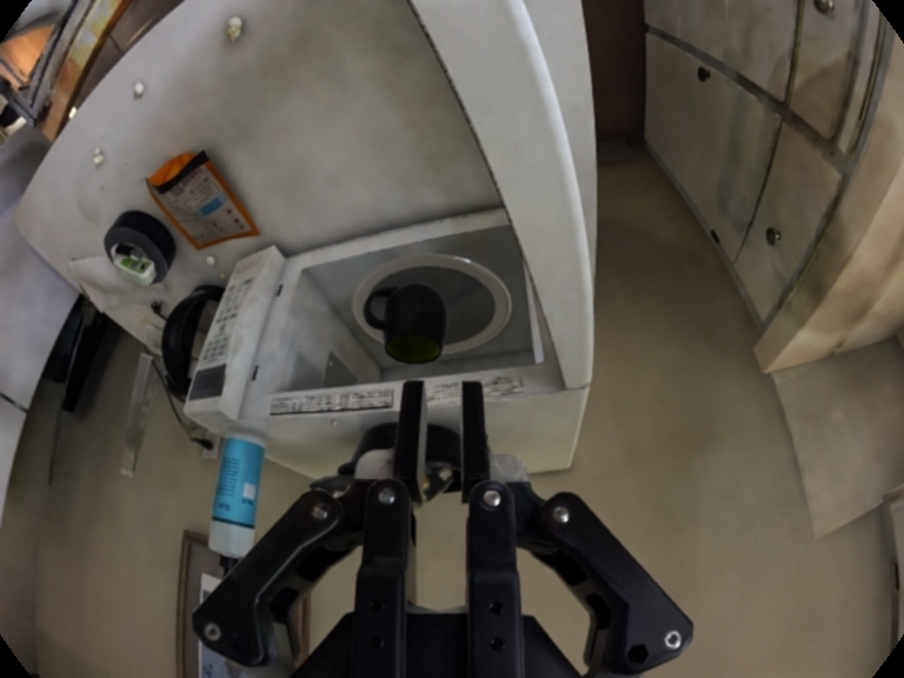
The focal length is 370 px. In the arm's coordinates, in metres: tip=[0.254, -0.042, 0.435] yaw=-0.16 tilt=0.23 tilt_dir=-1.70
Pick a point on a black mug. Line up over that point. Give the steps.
Black mug: at (414, 305)
Where the gripper would land: (446, 68)
Gap right in the picture ≈ -0.048 m
Gap up in the picture ≈ -0.298 m
Picture right, in the arm's axes = (cos(yaw), sin(yaw)) = (cos(-0.16), sin(-0.16)) = (0.987, -0.159)
Picture up, in the arm's axes = (-sin(yaw), cos(yaw)) = (0.159, 0.987)
Move = gap right × picture right + gap up × picture up = -0.048 × (0.987, -0.159) + (-0.298) × (0.159, 0.987) = (-0.095, -0.286) m
Goal = tip + move = (0.254, -0.042) + (-0.095, -0.286) = (0.159, -0.328) m
Length of the move = √((-0.095)² + (-0.286)²) = 0.301 m
Lined up before the move (within 0.02 m)? 0.301 ≥ 0.02, so no
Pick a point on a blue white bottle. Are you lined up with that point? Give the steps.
Blue white bottle: at (237, 534)
Where the gripper would land: (446, 68)
Gap right in the picture ≈ -0.268 m
Gap up in the picture ≈ -0.323 m
Picture right, in the arm's axes = (cos(yaw), sin(yaw)) = (cos(-0.16), sin(-0.16)) = (0.987, -0.159)
Picture up, in the arm's axes = (-sin(yaw), cos(yaw)) = (0.159, 0.987)
Move = gap right × picture right + gap up × picture up = -0.268 × (0.987, -0.159) + (-0.323) × (0.159, 0.987) = (-0.316, -0.276) m
Goal = tip + move = (0.254, -0.042) + (-0.316, -0.276) = (-0.062, -0.318) m
Length of the move = √((-0.316)² + (-0.276)²) = 0.420 m
Lined up (within 0.02 m)? 0.420 ≥ 0.02, so no
